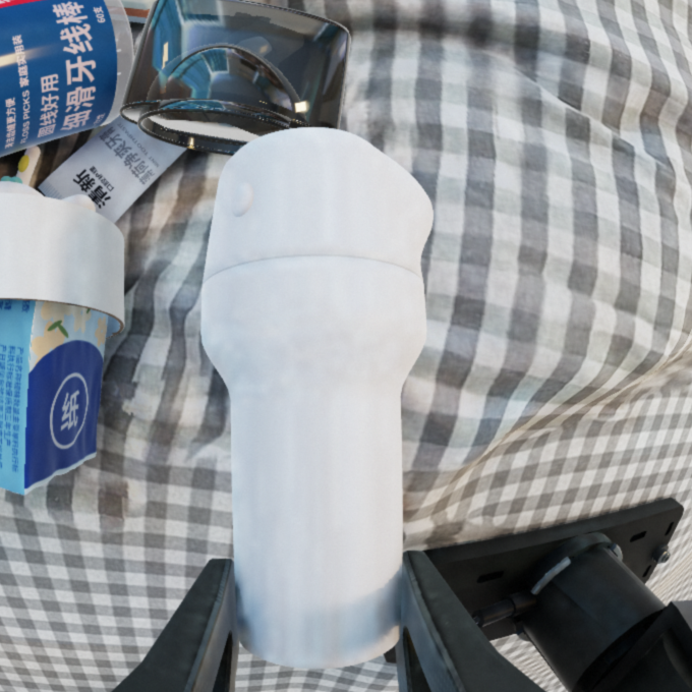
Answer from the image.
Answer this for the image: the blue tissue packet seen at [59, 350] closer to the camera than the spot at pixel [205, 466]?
Yes.
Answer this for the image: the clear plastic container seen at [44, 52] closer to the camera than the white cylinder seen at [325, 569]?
No.
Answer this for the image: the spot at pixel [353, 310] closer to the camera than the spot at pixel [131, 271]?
Yes.
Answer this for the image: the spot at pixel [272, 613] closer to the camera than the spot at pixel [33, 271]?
Yes.
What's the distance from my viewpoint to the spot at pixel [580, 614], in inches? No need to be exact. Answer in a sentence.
The depth of the spot at pixel [580, 614] is 7 inches.
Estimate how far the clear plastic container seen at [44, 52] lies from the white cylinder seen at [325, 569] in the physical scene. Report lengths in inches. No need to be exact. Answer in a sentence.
Measured point to point, the white cylinder seen at [325, 569] and the clear plastic container seen at [44, 52] are 7 inches apart.
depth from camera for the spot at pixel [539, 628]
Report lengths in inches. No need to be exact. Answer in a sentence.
The z-distance from the camera to the spot at pixel [539, 628] is 8 inches.
